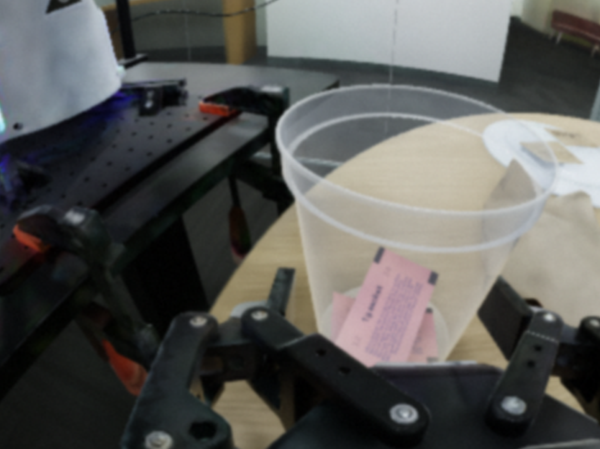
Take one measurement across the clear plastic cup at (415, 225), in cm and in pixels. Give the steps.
Physical size ≈ 8.4 cm
Endpoints: (275, 132), (496, 278)
Apparent size = √((496 − 275)² + (278 − 132)²) = 265 px
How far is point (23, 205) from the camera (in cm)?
22.1
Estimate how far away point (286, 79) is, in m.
0.46
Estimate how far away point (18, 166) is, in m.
0.22
